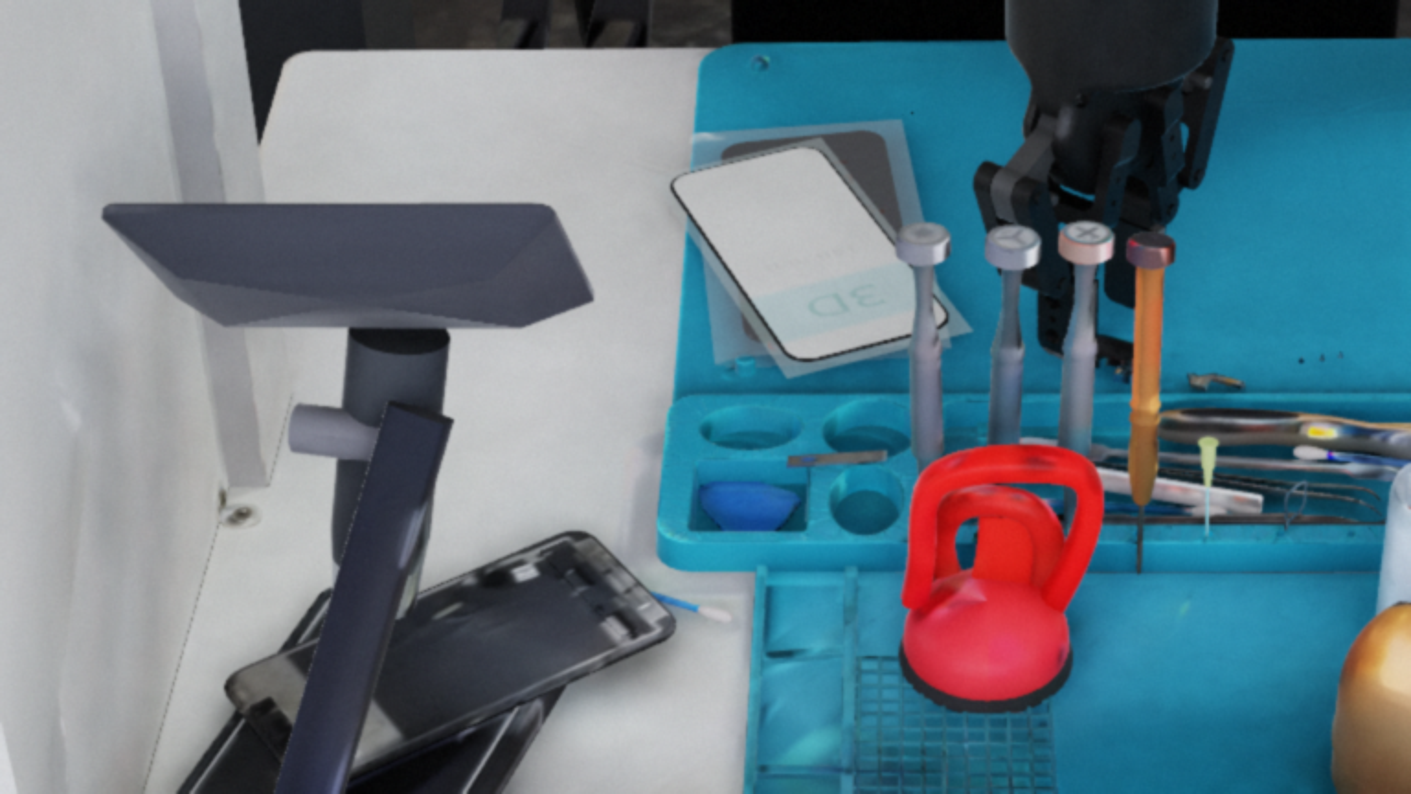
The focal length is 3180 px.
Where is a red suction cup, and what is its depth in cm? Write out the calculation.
Position in the image: (1002, 653)
Opposite edges: (985, 712), (1013, 444)
Size in the image = √((1013 - 985)² + (712 - 444)²) = 269 px
True size ≈ 9.1 cm
Depth = focal length · true size / size in the image = 3180 · 9.1 / 269 = 107.6 cm
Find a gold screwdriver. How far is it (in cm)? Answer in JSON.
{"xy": [1151, 282], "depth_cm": 106.3}
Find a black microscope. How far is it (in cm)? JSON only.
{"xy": [399, 392], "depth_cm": 98.1}
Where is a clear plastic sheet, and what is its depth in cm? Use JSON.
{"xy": [877, 144], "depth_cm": 133.3}
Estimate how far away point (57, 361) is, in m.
0.944
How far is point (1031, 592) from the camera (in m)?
1.073
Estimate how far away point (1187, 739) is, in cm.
104.7
